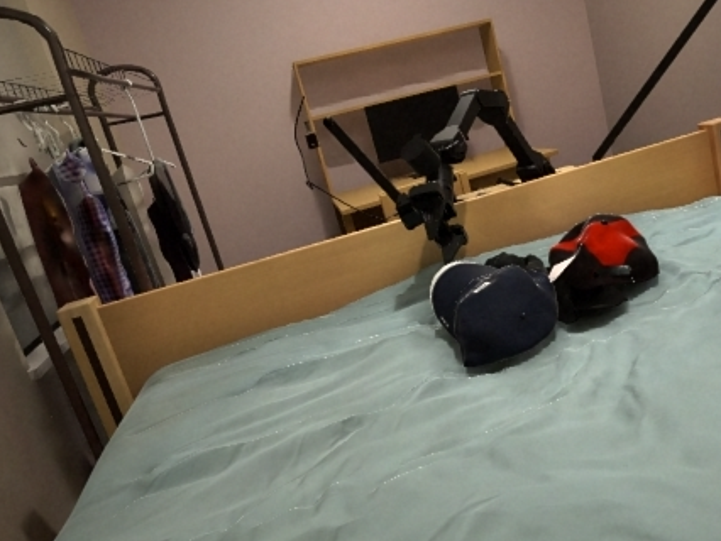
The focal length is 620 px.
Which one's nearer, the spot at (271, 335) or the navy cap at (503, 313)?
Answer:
the navy cap at (503, 313)
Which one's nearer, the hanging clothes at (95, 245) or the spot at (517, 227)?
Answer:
the spot at (517, 227)
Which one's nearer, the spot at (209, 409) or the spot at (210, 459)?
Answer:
the spot at (210, 459)
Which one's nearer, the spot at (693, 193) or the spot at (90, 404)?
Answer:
the spot at (693, 193)
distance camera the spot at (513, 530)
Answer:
~0.6 m
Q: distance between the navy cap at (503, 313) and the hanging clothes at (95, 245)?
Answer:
~1.2 m
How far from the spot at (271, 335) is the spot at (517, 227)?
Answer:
~0.6 m
